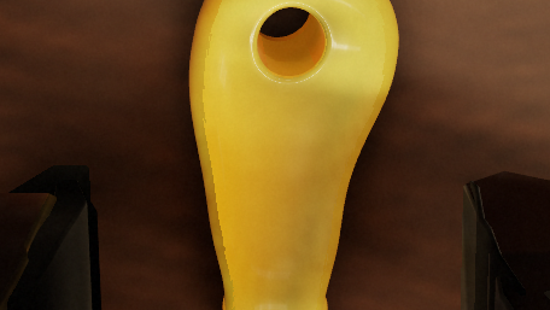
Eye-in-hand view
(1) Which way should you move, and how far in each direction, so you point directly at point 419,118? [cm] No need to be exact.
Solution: 2 cm to the right, 1 cm up
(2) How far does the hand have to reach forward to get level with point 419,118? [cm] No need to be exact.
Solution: roughly 3 cm
